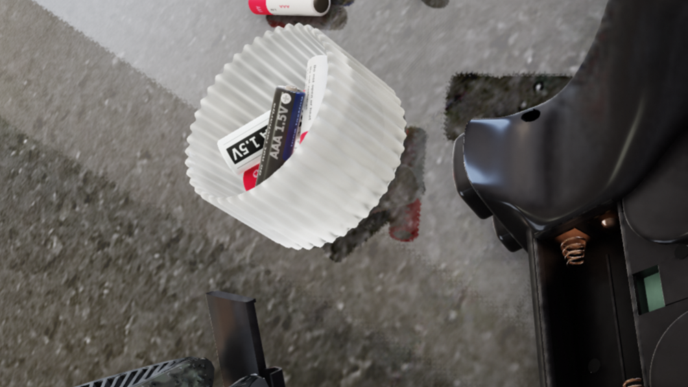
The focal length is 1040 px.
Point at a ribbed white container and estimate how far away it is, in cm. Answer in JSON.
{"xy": [338, 188], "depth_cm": 33.4}
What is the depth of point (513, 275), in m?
0.292
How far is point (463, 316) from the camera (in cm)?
29.8
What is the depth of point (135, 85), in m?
0.501
